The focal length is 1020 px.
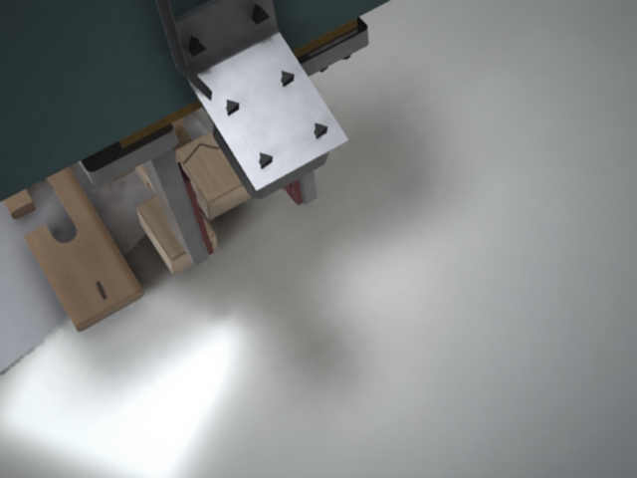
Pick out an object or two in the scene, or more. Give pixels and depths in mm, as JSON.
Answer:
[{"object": "flat notched wood board", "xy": [80, 274], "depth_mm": 375}]

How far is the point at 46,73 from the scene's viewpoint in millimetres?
234

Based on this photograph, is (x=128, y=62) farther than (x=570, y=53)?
No

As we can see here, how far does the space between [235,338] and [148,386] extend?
3.7 centimetres

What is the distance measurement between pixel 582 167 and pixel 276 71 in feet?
0.655

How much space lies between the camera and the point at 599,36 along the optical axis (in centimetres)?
43.9

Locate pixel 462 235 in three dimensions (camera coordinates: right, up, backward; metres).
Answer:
(0.057, 0.001, -0.404)

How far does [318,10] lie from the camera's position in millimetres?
269

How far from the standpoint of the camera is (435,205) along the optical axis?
16.05 inches

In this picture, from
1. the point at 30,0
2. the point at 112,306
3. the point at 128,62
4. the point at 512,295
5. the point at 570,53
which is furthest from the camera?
the point at 570,53

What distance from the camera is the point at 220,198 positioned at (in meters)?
0.379

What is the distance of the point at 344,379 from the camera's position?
1.254ft

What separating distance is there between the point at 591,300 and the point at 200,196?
15.7 centimetres

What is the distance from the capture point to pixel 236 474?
1.208ft

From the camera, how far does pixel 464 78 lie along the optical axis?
1.401 feet

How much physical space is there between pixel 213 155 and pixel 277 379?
0.087 m

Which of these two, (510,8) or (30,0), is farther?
(510,8)

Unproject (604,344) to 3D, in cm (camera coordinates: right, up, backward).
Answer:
(11.1, -4.1, -39.5)
